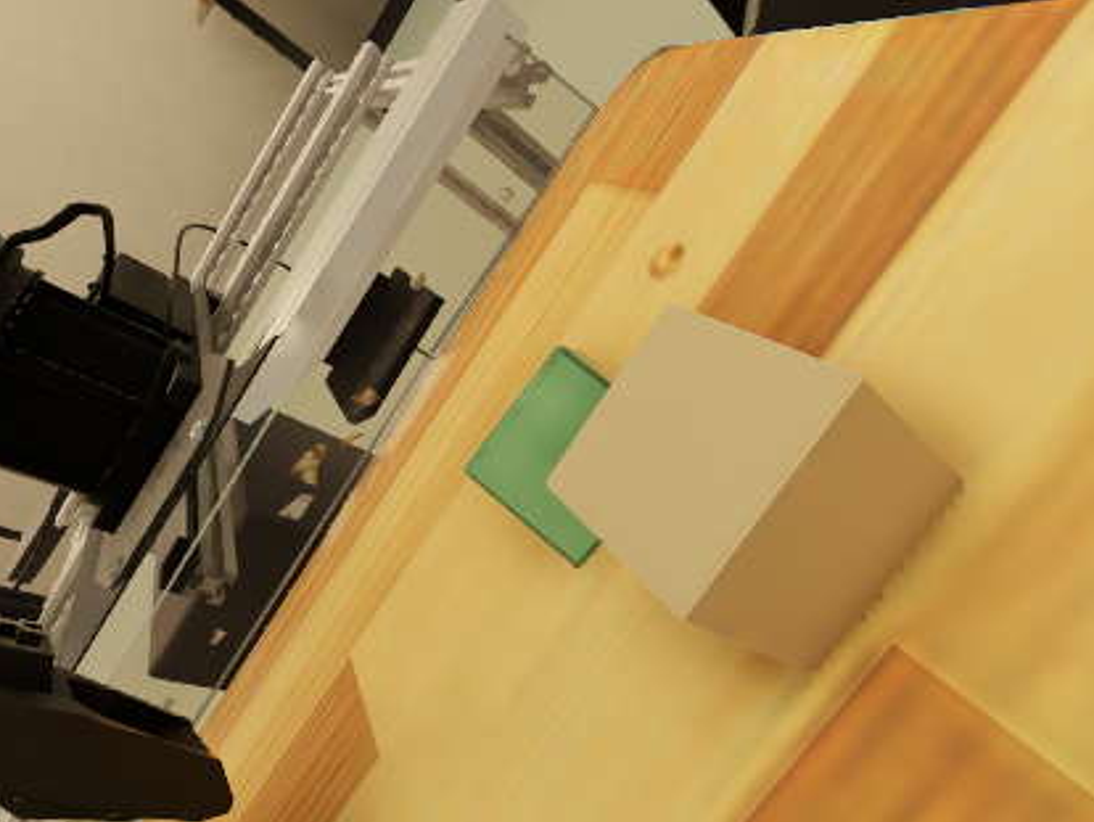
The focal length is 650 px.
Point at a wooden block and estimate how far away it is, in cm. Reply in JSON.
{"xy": [749, 466], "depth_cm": 6.6}
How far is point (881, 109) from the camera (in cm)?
10.8
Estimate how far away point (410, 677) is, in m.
0.142
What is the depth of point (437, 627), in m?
0.142
